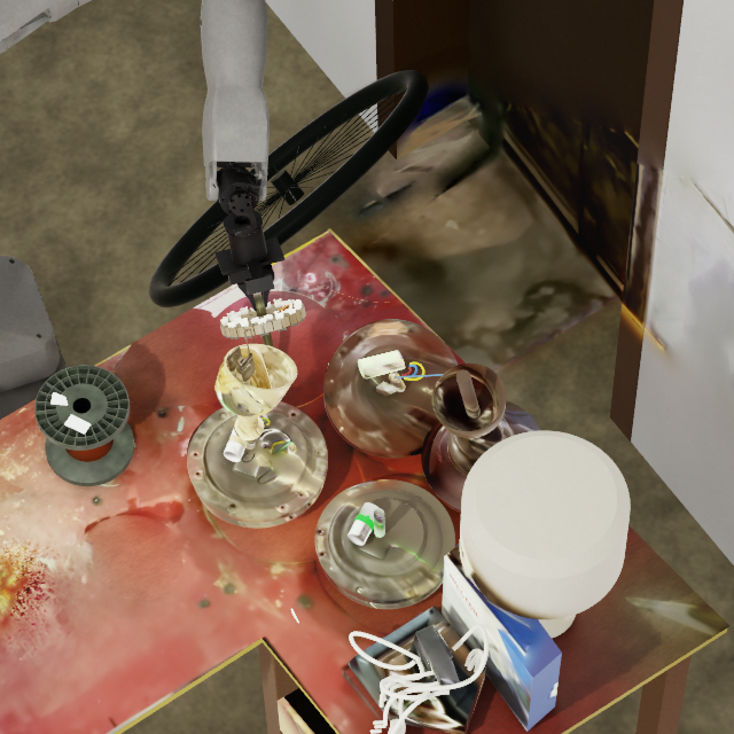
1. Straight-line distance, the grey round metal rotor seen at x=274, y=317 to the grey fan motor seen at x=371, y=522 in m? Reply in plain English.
About 0.40 meters apart.
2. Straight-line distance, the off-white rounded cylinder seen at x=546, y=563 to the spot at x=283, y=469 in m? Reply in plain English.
About 0.55 meters apart.
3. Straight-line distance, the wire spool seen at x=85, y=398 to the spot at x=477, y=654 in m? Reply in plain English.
About 0.75 meters apart.
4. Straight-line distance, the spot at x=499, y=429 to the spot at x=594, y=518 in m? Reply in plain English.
About 0.33 meters apart.
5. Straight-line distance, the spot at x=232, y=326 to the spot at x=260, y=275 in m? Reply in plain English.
About 0.13 meters apart.
